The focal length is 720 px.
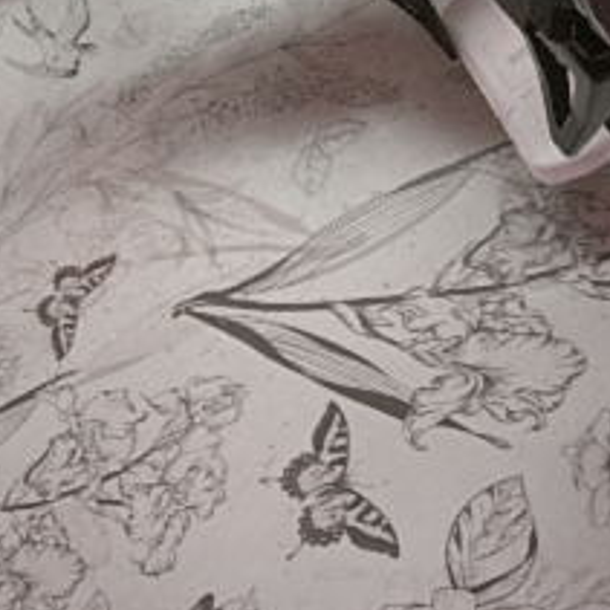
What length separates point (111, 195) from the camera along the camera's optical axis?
0.585 metres

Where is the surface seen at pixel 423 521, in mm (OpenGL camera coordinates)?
(65, -121, -408)

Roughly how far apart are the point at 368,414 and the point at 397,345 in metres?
0.046

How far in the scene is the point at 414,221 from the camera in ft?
1.539

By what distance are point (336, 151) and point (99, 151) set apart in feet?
0.719

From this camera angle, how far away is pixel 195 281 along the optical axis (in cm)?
52.3

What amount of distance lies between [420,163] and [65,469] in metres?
0.327

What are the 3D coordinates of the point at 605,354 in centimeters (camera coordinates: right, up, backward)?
(16.4, -2.7, -39.8)

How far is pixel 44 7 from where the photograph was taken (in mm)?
704

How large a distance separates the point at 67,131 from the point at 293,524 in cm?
39.9

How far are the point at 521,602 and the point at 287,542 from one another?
135 millimetres

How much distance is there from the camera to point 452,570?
1.292 ft

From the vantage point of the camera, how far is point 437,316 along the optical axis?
44.2 centimetres

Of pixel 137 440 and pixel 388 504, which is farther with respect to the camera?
pixel 137 440

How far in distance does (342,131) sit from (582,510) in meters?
0.292

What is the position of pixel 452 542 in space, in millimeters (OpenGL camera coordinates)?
(80, -129, -398)

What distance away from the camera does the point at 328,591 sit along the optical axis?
41.6cm

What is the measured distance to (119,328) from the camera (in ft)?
1.761

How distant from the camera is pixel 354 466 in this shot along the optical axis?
433 mm
